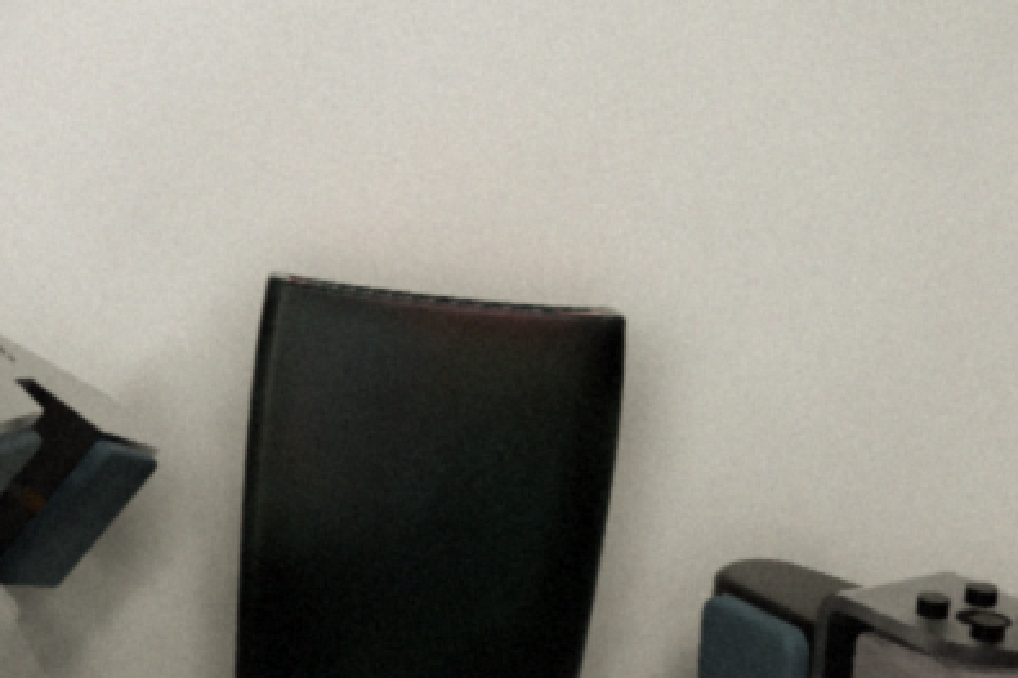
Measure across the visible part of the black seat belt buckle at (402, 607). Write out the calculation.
Actual size: about 4.8 cm
Edges: (237, 590), (590, 628)
Size in the image = sqrt((590 - 237)^2 + (628 - 590)^2) = 355 px
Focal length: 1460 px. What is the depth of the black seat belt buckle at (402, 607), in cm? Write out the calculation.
Depth = focal length * actual size / size in the image = 1460 * 4.8 / 355 = 19.7 cm
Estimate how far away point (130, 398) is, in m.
0.221
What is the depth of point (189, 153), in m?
0.221
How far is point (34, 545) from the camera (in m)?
0.182
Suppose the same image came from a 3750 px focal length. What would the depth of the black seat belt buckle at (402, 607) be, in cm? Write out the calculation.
Depth = focal length * actual size / size in the image = 3750 * 4.8 / 355 = 50.7 cm
